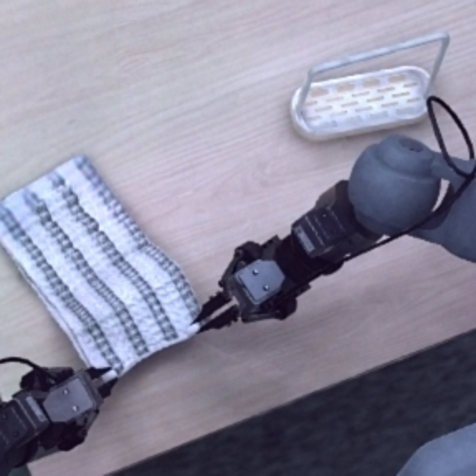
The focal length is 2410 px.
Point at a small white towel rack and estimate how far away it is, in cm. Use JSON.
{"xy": [321, 104], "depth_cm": 278.1}
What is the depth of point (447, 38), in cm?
263.9
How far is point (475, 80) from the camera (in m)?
2.824
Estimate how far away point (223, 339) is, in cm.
270.8
